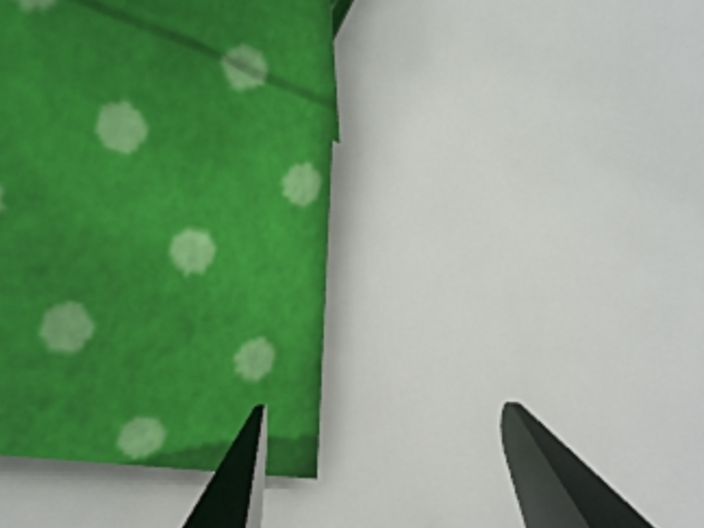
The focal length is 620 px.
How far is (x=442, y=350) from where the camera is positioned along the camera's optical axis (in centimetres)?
15.5

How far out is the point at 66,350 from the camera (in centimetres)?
10.5

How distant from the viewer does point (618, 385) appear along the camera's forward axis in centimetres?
18.3

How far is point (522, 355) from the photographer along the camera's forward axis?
167 mm

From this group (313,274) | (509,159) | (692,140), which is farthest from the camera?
(692,140)

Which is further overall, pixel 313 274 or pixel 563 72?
pixel 563 72

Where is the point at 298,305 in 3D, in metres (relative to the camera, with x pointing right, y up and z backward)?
(-0.011, -0.008, -0.125)

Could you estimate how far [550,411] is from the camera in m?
0.173

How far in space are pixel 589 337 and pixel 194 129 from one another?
12.4cm

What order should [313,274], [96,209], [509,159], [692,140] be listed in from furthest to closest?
[692,140] → [509,159] → [313,274] → [96,209]

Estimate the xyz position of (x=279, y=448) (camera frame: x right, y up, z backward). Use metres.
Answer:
(-0.015, -0.038, -0.128)

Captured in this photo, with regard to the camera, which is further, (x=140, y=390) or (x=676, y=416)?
(x=676, y=416)

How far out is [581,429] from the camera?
0.585 ft

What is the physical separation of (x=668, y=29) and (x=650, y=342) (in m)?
0.090

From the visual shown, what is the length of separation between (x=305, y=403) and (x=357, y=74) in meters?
0.073

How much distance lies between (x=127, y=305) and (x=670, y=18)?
167mm

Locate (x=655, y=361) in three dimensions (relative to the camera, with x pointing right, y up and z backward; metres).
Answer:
(0.089, -0.028, -0.189)

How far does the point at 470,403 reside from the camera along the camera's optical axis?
161 millimetres

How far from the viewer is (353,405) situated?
0.478ft

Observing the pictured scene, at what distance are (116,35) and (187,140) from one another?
2.1 centimetres

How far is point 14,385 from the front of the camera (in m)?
0.101

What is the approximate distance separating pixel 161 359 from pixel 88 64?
0.054m

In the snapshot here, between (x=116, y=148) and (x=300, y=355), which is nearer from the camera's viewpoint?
(x=116, y=148)
